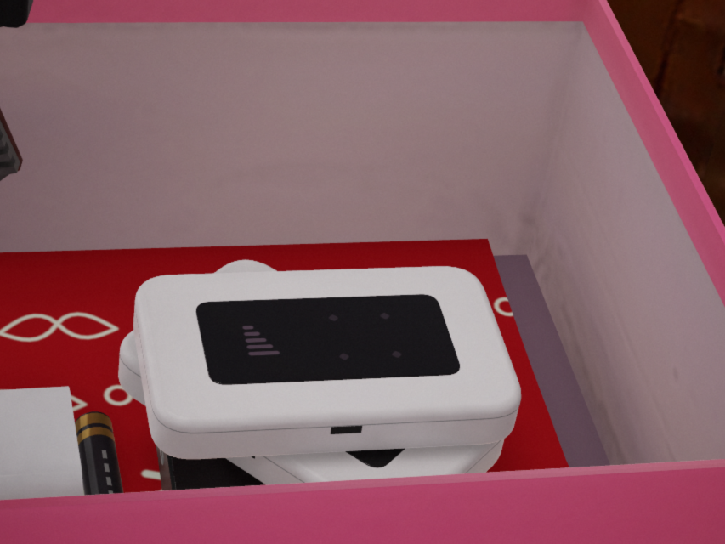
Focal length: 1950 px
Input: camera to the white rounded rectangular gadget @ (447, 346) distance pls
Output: About 51.1 cm.
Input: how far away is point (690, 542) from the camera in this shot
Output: About 43.8 cm.
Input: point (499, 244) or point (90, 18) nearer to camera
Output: Point (90, 18).
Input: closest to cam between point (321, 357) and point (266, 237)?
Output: Point (321, 357).
